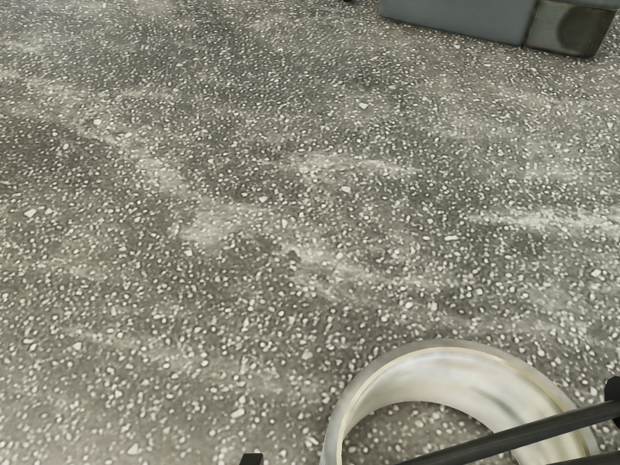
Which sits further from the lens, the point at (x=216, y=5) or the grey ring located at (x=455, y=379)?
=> the point at (x=216, y=5)
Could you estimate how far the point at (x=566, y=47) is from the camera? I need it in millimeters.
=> 369 mm
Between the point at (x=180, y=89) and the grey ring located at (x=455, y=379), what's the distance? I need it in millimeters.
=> 257 mm
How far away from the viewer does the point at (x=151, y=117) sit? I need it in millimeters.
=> 339 mm
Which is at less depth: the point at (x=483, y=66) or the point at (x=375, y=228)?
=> the point at (x=375, y=228)
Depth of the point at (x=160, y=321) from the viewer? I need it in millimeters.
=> 252 mm
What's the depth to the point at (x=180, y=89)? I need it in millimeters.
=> 355 mm
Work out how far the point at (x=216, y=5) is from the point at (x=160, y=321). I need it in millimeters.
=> 272 mm
